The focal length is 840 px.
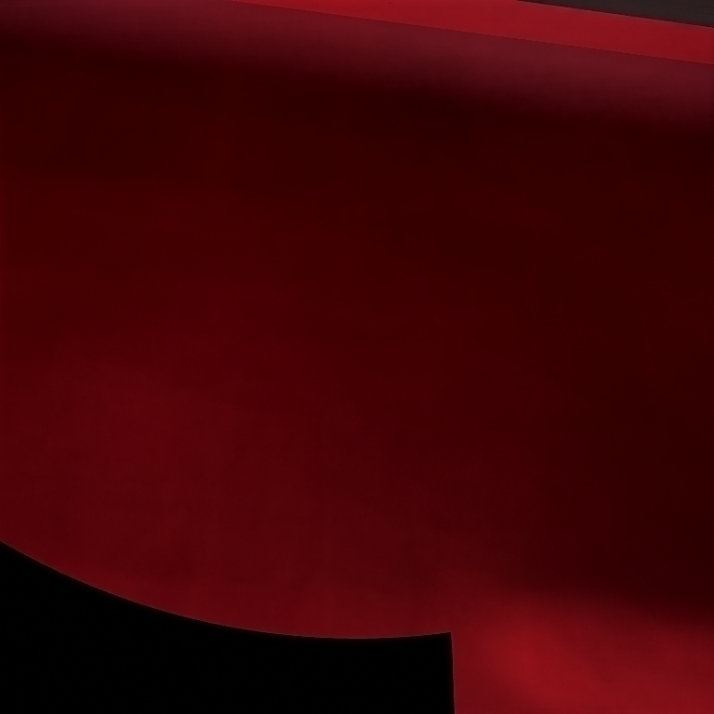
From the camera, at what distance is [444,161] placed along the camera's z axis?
40.02 inches

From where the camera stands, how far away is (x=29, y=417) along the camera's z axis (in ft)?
2.351

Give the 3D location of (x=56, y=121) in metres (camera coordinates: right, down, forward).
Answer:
(-0.343, -0.269, 0.955)

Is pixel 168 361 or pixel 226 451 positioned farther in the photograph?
pixel 168 361

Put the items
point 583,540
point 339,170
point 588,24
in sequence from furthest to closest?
point 588,24 → point 339,170 → point 583,540

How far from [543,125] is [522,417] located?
0.474 meters

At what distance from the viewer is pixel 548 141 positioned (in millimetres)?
1073

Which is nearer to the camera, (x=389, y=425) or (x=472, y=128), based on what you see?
(x=389, y=425)

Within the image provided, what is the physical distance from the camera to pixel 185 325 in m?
0.803

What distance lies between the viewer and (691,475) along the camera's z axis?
784mm

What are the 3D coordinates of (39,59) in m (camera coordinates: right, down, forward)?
(-0.386, -0.362, 1.019)

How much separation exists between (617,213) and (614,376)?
25.5cm

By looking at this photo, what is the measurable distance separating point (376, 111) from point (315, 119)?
8.4 cm

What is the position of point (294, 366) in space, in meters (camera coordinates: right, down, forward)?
(-0.059, 0.009, 0.792)

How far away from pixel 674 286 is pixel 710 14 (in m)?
0.340

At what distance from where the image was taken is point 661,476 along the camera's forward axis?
2.554 ft

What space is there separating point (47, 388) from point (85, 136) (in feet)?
1.145

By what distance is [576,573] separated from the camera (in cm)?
70.5

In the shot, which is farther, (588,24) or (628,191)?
(588,24)

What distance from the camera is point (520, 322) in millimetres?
872

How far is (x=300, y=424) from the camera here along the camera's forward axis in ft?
2.474

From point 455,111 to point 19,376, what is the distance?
64.1 cm

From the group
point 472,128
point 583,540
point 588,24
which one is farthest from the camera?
point 588,24
